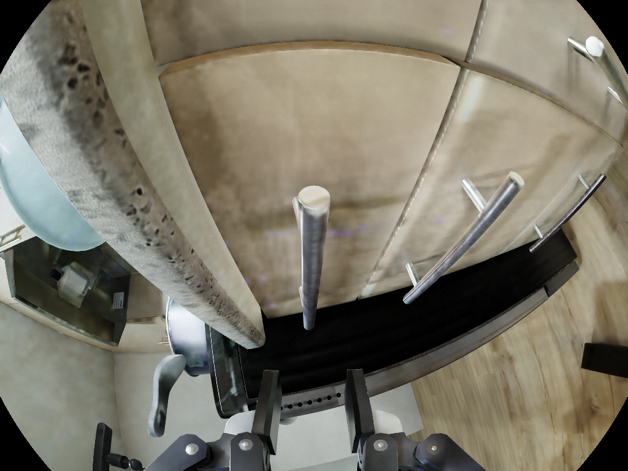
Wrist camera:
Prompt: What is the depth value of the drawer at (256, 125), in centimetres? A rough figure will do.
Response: I'd say 9 centimetres.

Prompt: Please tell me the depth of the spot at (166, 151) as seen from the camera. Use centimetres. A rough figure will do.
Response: 8 centimetres.

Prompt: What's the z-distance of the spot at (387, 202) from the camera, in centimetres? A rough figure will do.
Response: 16 centimetres, roughly.

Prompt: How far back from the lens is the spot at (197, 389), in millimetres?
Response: Roughly 1473 millimetres from the viewpoint.

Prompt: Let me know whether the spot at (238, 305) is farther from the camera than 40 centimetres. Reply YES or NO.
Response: NO

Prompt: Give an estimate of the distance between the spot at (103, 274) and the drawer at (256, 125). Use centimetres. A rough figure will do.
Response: Around 149 centimetres.

